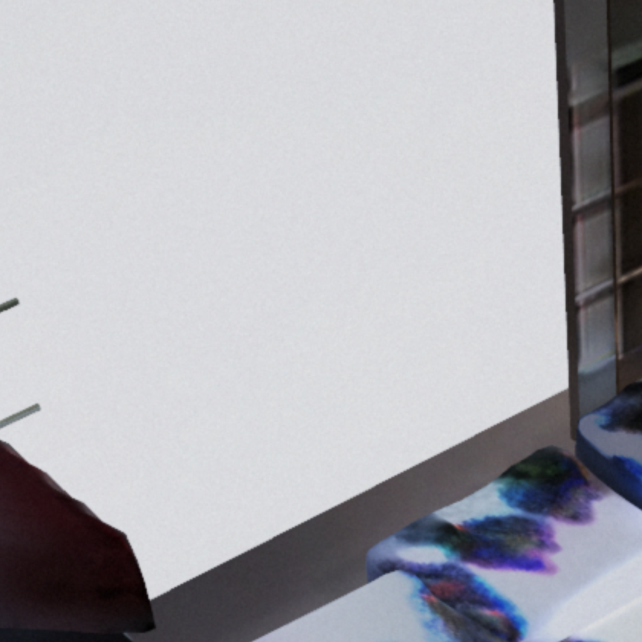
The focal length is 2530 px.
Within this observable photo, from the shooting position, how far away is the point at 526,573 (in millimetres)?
2267

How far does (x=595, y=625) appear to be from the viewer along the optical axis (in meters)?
2.211

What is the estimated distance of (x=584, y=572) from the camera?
2264mm

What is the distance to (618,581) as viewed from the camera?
2265 mm

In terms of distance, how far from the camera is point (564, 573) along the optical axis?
7.425 feet

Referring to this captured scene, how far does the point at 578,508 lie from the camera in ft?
7.638

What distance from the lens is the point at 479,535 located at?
230.9 cm

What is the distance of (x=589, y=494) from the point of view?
7.690ft

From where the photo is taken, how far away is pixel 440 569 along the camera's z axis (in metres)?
2.277
